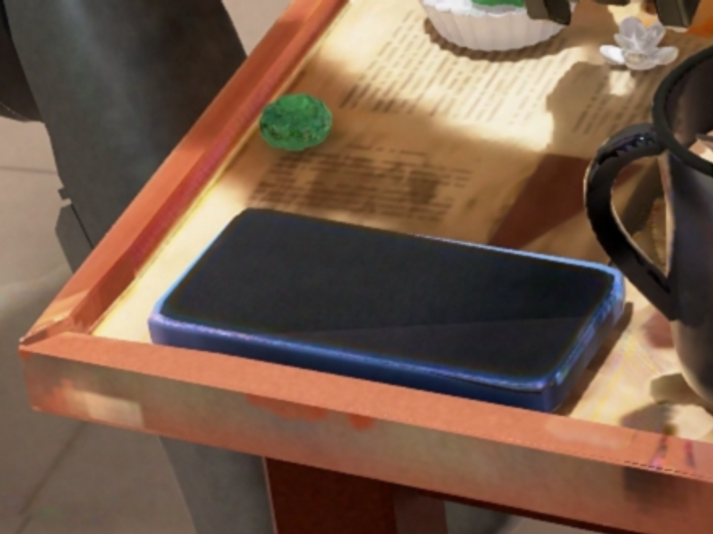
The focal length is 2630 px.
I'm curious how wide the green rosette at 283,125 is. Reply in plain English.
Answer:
For the green rosette at 283,125, the width is 25 mm.
